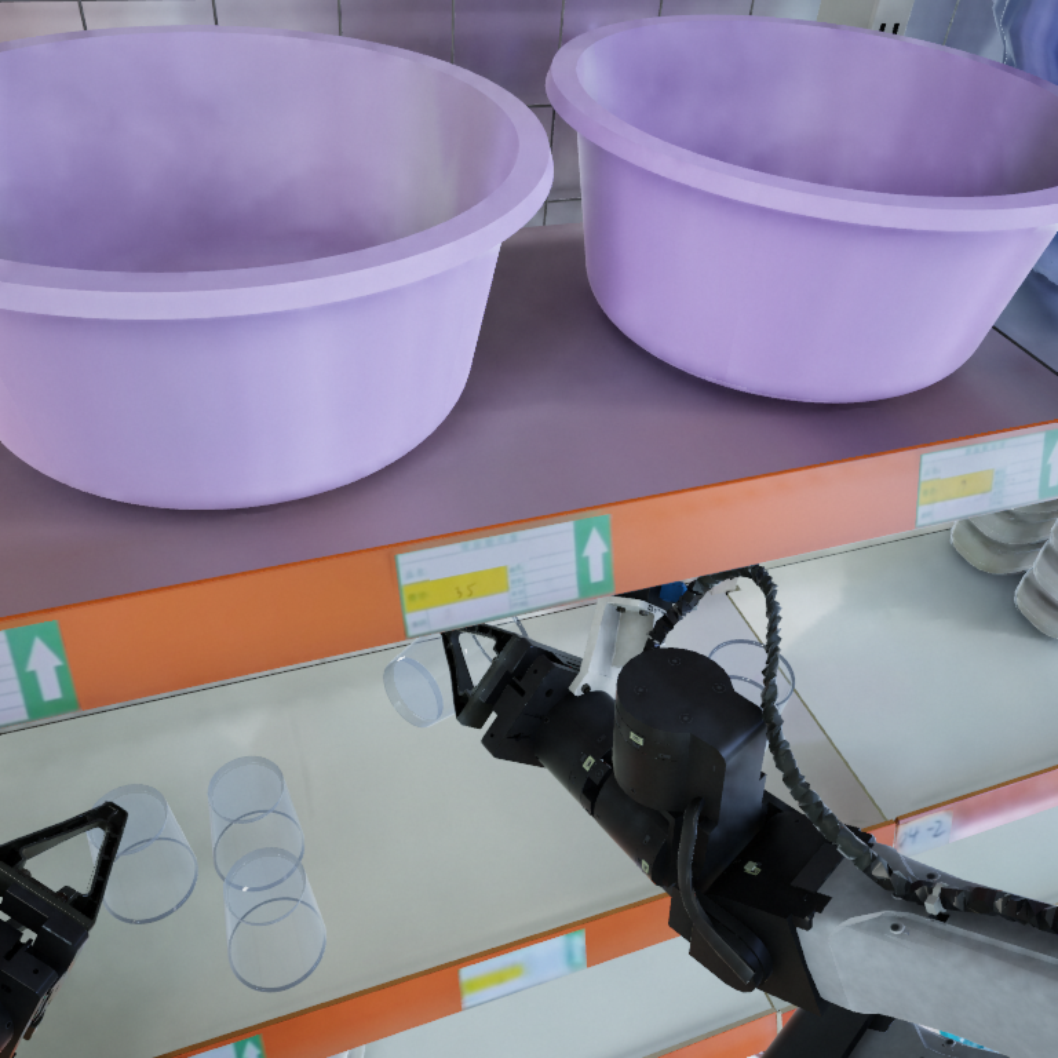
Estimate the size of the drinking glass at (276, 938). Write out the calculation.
True span ≈ 10.0 cm
Edge pixels: (268, 847), (281, 991)
Span in the image = √((281 − 268)² + (991 − 847)²) = 145 px
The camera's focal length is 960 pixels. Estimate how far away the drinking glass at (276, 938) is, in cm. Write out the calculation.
Depth = focal length × true span ÷ span in the image = 960 × 10.0 ÷ 145 = 66.2 cm
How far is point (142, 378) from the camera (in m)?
0.34
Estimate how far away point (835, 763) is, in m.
0.83
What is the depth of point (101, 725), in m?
0.80
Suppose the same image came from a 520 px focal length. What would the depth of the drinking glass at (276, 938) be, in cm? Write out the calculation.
Depth = focal length × true span ÷ span in the image = 520 × 10.0 ÷ 145 = 35.9 cm
